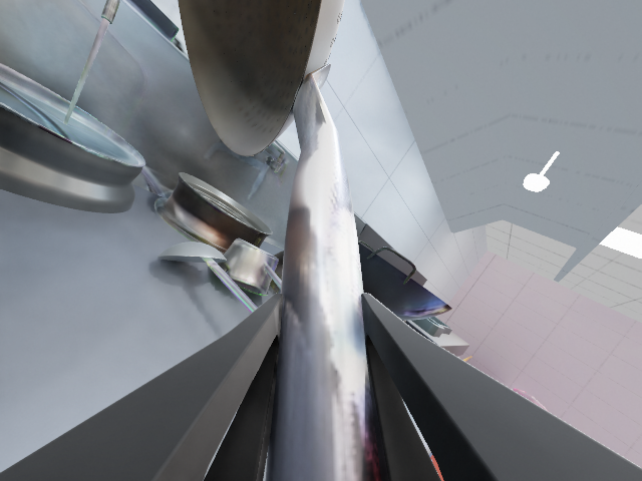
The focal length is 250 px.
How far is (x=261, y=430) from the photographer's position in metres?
0.066

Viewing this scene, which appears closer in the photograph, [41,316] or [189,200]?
[41,316]

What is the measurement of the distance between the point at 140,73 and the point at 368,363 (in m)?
1.002

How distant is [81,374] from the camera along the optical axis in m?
0.240

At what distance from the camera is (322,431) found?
0.213 ft

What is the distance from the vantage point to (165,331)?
351mm

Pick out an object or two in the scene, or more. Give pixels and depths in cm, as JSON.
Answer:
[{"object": "steel water pot", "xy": [22, 102], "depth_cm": 47.7}, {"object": "large ladle", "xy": [322, 394], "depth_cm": 6.9}, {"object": "steel ladle", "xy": [201, 255], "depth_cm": 46.3}]

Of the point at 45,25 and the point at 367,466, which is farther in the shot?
the point at 45,25

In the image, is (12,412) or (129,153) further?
(129,153)

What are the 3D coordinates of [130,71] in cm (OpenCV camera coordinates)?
(-54.7, -48.6, 71.6)

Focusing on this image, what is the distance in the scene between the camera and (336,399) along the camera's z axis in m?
0.069

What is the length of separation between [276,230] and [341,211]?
1.234m

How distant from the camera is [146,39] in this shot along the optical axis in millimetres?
716

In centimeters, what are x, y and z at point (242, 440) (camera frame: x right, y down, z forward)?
(-2.1, 5.2, 6.5)

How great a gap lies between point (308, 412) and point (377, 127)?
1852mm

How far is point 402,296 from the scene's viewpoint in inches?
25.62

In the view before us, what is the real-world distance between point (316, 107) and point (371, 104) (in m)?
1.647

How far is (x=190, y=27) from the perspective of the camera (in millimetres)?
290
